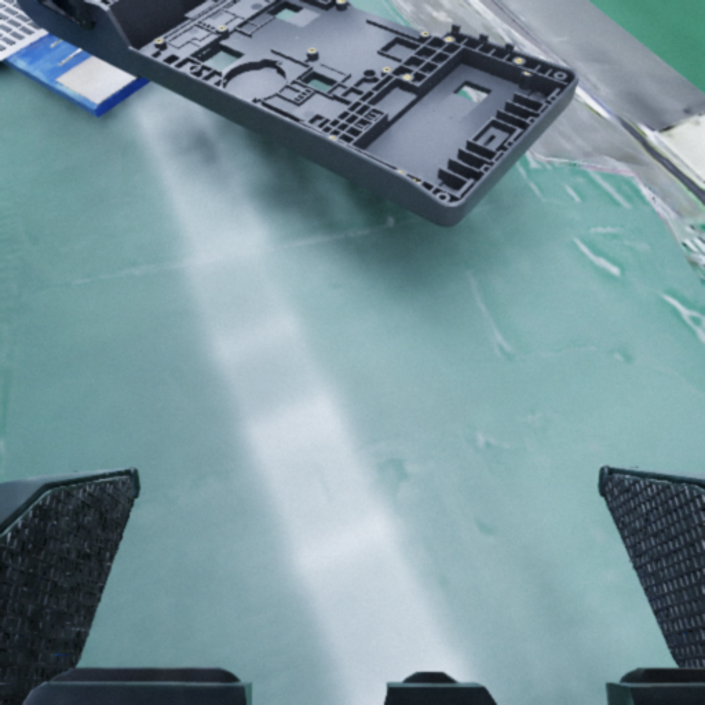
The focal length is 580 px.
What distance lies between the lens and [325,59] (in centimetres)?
20.3

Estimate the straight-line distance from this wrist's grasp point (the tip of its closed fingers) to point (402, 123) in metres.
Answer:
0.126

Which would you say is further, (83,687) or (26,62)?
(26,62)

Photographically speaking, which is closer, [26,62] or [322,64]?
[322,64]

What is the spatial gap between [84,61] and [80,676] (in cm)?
31.8

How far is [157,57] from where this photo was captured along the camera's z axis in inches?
8.13

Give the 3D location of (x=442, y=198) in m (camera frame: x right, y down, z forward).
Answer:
(0.025, -0.043, 0.161)

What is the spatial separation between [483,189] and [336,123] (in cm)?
5.2

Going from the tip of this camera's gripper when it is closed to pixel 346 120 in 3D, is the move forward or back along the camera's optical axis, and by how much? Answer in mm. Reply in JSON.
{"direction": "forward", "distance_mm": 74}

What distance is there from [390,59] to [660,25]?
7.03 inches

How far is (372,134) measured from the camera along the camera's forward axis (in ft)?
0.589

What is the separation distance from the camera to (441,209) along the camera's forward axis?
15.7 cm

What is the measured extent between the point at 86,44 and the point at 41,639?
21.8 cm

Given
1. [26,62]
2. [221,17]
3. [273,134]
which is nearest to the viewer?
[273,134]

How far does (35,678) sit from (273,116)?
153 millimetres

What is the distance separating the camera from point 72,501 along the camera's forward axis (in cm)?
8.1

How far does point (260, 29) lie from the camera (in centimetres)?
21.5

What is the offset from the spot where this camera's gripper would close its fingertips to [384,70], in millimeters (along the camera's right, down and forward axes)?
(9, -117, 88)

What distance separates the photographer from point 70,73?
0.274 meters

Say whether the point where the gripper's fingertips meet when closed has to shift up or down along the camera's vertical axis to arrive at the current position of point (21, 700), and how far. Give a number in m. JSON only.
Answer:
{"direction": "down", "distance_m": 0.018}

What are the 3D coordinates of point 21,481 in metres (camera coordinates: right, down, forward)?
(-0.045, 0.017, 0.079)

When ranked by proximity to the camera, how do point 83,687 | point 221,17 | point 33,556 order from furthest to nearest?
1. point 221,17
2. point 33,556
3. point 83,687

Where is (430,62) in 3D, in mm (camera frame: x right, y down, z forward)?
(26, -97, 194)

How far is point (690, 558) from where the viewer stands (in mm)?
77

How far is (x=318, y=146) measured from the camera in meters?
0.172
